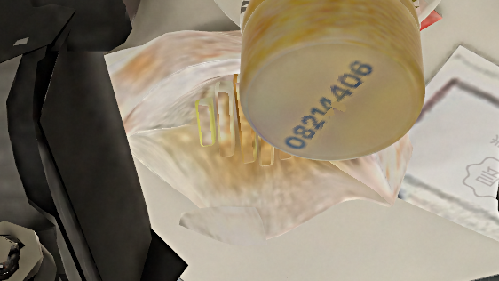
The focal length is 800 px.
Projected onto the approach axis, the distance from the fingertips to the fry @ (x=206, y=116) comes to 7.7 inches.
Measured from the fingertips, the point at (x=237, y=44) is 10.5 inches away.
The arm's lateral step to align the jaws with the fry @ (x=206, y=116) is 2.4 inches left.
